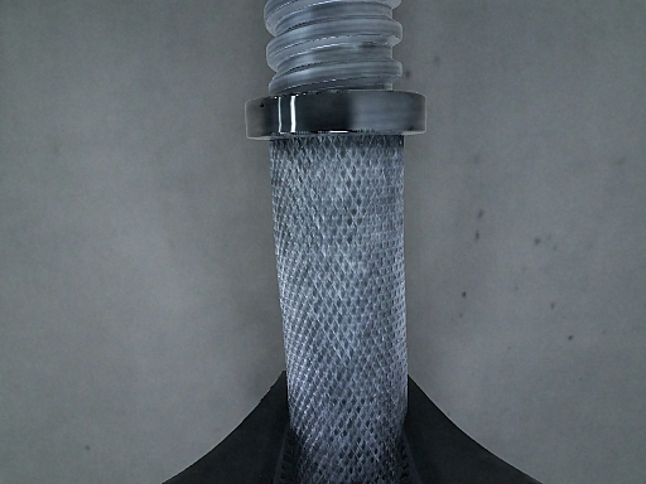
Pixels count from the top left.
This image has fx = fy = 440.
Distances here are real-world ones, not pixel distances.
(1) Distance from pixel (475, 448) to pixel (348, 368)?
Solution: 2.6 cm
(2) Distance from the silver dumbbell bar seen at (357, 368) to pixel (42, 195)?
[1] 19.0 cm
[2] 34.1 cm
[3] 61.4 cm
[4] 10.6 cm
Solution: 4
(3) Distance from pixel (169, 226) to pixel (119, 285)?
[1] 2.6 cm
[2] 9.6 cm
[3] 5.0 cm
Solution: 1
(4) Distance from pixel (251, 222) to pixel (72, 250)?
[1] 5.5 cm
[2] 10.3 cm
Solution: 1
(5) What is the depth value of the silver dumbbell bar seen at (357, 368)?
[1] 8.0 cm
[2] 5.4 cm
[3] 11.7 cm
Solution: 1
